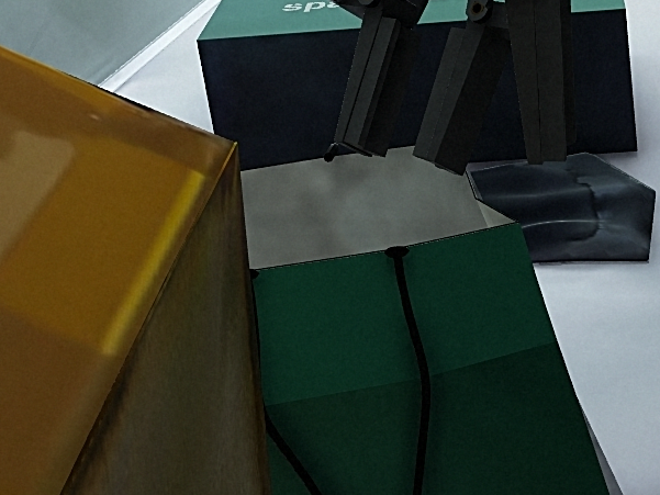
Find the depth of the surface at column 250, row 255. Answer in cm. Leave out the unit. 78.7
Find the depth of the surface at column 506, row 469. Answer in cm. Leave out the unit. 70.5
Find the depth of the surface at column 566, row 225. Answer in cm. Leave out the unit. 120.3
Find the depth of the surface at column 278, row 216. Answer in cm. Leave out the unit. 78.1
